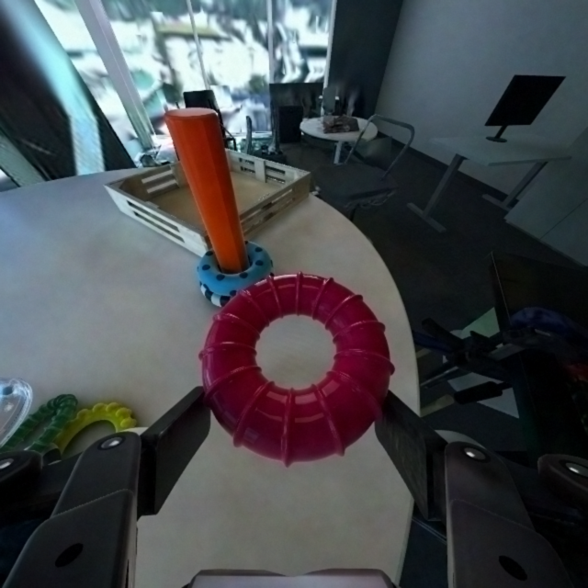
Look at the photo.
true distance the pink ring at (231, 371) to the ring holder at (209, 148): 16.9 cm
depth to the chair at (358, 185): 131.2 cm
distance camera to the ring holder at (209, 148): 15.6 cm
